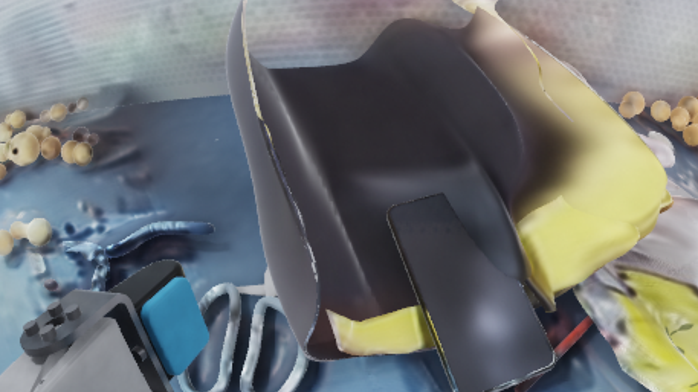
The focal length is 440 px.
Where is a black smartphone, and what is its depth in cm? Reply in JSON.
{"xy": [474, 345], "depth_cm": 25.6}
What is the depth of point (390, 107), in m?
0.37
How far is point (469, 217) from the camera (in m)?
0.30
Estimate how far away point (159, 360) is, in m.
0.10
